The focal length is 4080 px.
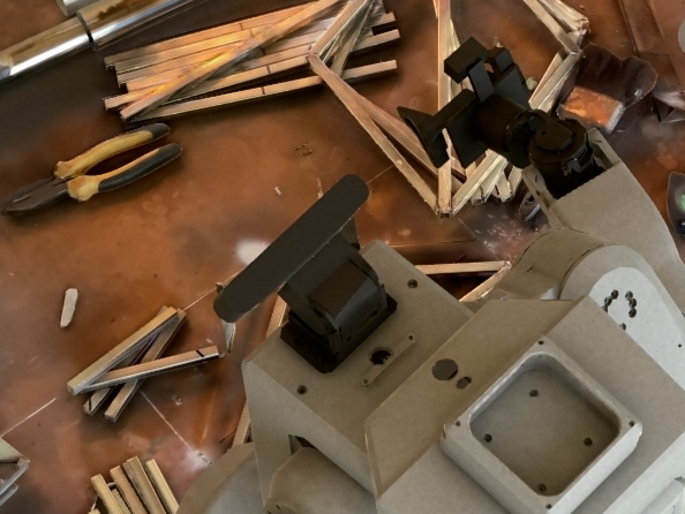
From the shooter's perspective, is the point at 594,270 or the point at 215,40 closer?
the point at 594,270

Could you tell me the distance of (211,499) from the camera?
4.091 meters

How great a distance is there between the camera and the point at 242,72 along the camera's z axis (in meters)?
4.680

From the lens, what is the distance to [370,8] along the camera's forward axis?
15.452 ft

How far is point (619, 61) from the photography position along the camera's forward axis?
461.4 centimetres

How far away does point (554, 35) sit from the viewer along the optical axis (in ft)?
15.226

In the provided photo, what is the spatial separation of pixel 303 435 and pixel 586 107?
3.292 ft

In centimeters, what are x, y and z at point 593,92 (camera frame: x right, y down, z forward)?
(28.4, -18.6, 461.5)

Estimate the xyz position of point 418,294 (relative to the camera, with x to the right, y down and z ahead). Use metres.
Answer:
(0.069, 0.034, 3.732)

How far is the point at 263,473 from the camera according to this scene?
12.727 feet

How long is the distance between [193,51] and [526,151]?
0.535 meters

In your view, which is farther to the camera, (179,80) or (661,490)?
(179,80)

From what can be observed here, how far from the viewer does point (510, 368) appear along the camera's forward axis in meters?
3.536

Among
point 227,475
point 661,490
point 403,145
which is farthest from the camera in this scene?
point 403,145

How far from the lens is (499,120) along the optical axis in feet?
14.151

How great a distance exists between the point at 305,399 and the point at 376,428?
0.400 ft

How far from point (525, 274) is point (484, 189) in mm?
740
